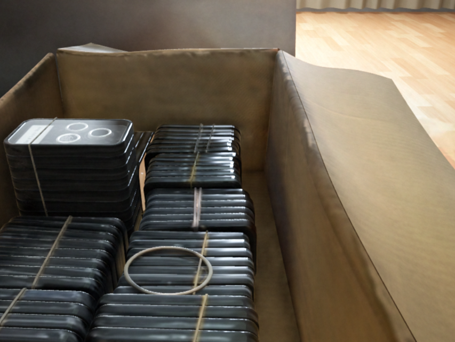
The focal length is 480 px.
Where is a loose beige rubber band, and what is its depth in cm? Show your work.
Pixel: (197, 288)
Edge pixels: (123, 270), (212, 270)
Size in pixels = 212 - 123 = 89 px
Physical size ≈ 5.3 cm
Distance from the camera = focal length · physical size / size in pixels = 480 · 5.3 / 89 = 28.6 cm
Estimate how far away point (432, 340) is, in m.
0.155
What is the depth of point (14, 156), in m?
0.335
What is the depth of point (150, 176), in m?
0.386
